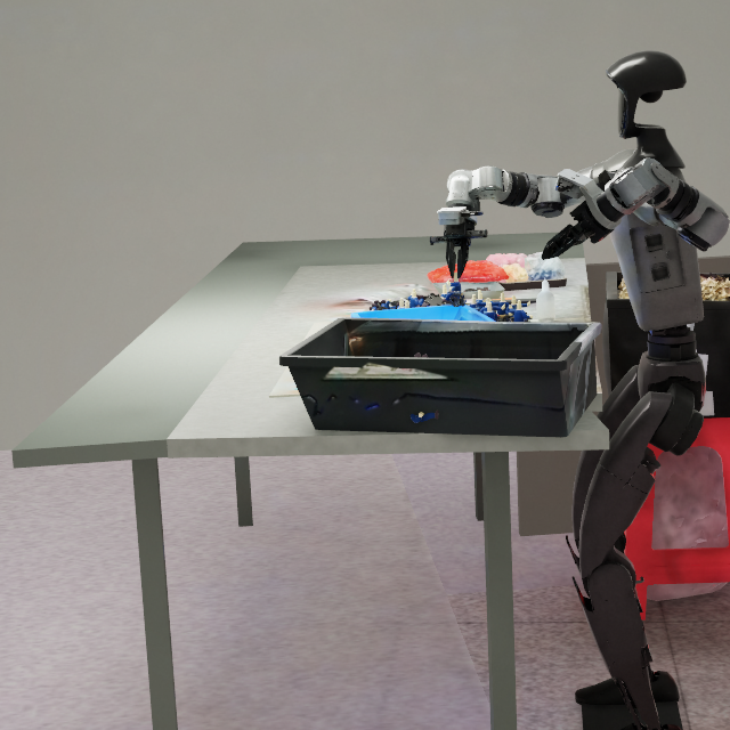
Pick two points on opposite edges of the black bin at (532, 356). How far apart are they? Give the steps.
Real size ≈ 48.4 cm
Edge pixels: (291, 374), (596, 380)
Size in the image = √((596 − 291)² + (380 − 374)²) = 305 px
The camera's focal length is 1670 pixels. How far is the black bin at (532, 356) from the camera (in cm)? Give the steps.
Distance = focal length × real size / size in the image = 1670 × 48.4 / 305 = 265.0 cm
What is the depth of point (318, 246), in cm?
457.3
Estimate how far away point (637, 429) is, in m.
2.94
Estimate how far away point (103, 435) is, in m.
2.60
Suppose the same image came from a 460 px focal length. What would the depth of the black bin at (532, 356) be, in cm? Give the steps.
Distance = focal length × real size / size in the image = 460 × 48.4 / 305 = 73.0 cm
